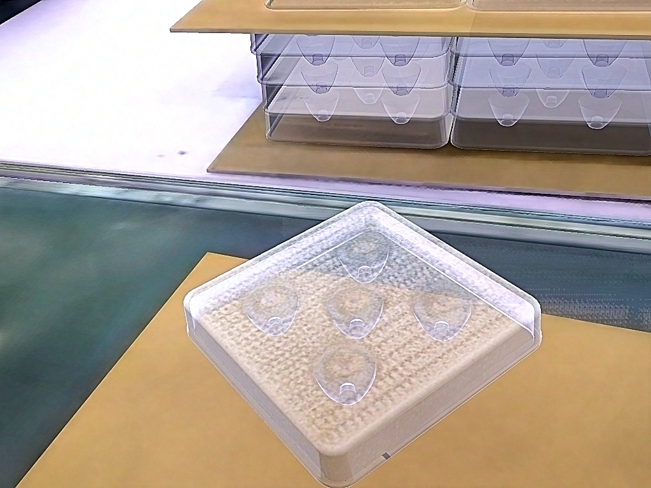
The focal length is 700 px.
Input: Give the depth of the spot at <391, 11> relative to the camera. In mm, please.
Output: 343 mm
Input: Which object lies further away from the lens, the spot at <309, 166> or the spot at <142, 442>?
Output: The spot at <309, 166>
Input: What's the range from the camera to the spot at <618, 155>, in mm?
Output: 351 mm
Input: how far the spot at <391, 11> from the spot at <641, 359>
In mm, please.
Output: 197 mm
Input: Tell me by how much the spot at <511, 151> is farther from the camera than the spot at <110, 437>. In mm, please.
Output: 118 mm
